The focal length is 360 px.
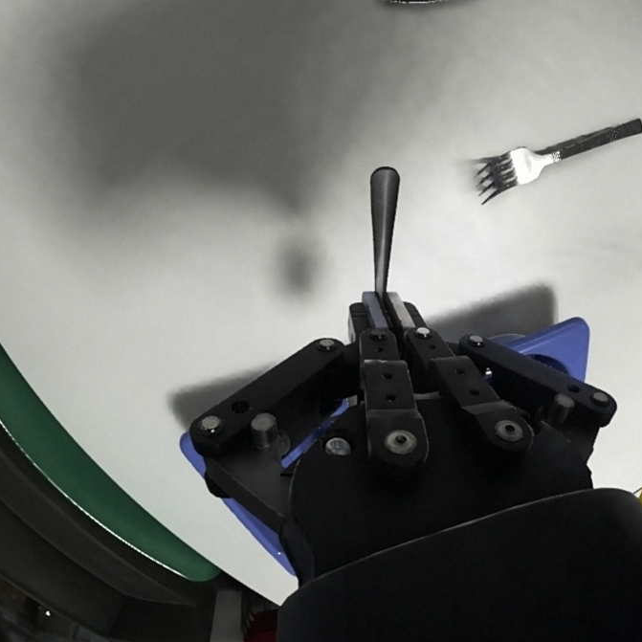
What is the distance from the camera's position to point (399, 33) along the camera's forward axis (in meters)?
0.180

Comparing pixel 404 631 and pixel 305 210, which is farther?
pixel 305 210

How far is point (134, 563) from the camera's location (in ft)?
3.956

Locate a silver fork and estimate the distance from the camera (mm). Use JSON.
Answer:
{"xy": [530, 164], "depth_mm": 215}

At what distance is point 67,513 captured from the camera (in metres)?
1.027

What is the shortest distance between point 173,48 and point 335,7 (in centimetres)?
10.9

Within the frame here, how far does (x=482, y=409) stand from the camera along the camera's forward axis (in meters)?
0.079

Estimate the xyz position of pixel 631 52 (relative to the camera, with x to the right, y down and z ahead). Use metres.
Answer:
(0.266, -0.223, 0.165)

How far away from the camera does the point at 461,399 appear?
86mm

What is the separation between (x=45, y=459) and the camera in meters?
0.337

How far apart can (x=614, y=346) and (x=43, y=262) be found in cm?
55.1

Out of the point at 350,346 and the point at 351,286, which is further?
the point at 351,286

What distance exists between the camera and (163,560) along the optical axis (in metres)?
0.426

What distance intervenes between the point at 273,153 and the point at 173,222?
0.084 m

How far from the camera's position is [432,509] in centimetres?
6.3

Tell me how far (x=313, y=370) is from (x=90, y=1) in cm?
29.6

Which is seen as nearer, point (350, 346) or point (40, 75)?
point (350, 346)

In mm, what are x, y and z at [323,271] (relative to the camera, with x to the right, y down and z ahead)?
(2, -35, 255)
